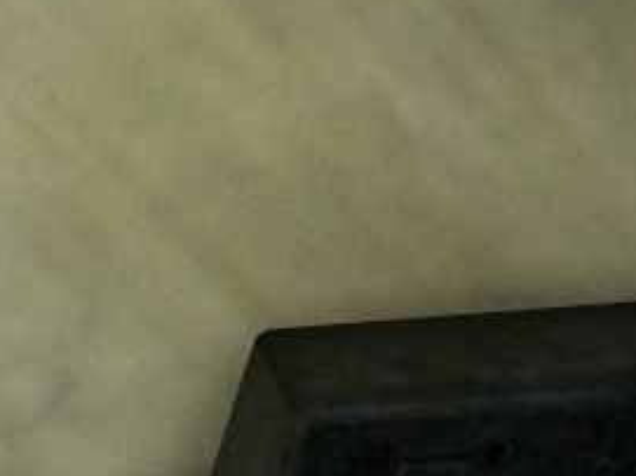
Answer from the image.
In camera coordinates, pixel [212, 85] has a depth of 10.5 cm.
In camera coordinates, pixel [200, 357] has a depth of 13.0 cm.
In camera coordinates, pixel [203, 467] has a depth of 14.5 cm.
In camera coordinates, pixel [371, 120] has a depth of 11.1 cm.
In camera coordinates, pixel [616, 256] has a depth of 12.9 cm.
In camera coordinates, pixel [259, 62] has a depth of 10.4 cm.
